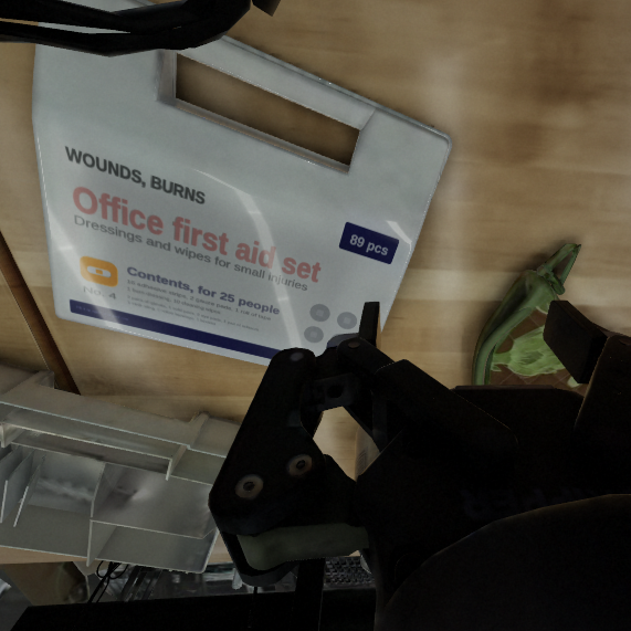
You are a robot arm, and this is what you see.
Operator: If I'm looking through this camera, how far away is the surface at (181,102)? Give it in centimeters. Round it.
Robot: It's 23 cm away.
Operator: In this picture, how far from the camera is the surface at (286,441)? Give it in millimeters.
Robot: Approximately 79 mm.
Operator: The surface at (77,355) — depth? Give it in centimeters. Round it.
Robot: I'd say 34 cm.
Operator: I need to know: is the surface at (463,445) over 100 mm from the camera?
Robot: no
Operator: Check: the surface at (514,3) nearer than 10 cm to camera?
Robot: no
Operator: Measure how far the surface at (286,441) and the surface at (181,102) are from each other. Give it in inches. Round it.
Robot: roughly 9 in
